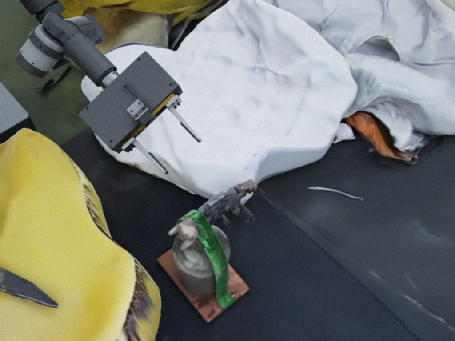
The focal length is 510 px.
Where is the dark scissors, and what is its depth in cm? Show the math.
Location: (32, 293)
Edge pixels: (23, 298), (31, 282)
Span in pixels = √((31 - 23)² + (298 - 282)²) = 18 px
Physical span ≈ 2.9 cm
Depth = focal length · physical span / span in pixels = 510 · 2.9 / 18 = 82.2 cm
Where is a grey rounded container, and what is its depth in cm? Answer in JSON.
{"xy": [213, 293], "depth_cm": 96.4}
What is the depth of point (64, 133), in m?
1.59
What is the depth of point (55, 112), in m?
1.63
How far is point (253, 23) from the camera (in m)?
1.15
